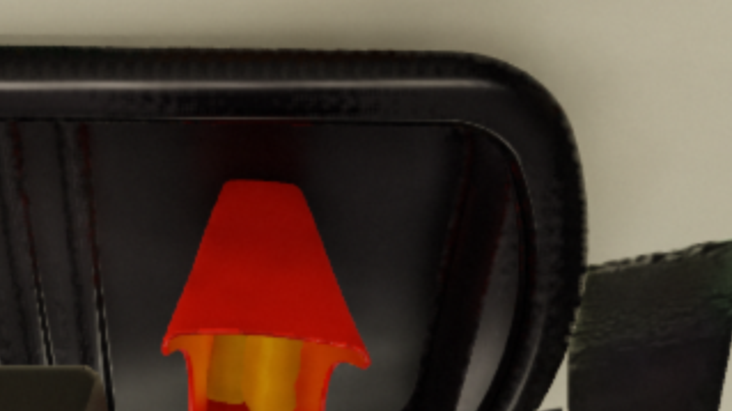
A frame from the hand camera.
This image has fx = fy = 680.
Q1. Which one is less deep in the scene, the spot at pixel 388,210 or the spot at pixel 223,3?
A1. Between the spot at pixel 388,210 and the spot at pixel 223,3, the one closer to the camera is the spot at pixel 223,3.

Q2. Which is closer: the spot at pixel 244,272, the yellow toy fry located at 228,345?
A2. Of the spot at pixel 244,272 and the yellow toy fry located at 228,345, nearest the camera position is the spot at pixel 244,272.

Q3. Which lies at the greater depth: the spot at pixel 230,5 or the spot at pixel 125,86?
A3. Between the spot at pixel 230,5 and the spot at pixel 125,86, the more distant from the lens is the spot at pixel 230,5.

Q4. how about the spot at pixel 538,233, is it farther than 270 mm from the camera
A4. no

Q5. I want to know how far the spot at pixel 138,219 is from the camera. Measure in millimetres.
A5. The spot at pixel 138,219 has a depth from the camera of 177 mm.

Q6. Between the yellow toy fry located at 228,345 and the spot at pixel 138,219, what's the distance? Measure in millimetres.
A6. The distance from the yellow toy fry located at 228,345 to the spot at pixel 138,219 is 42 mm.

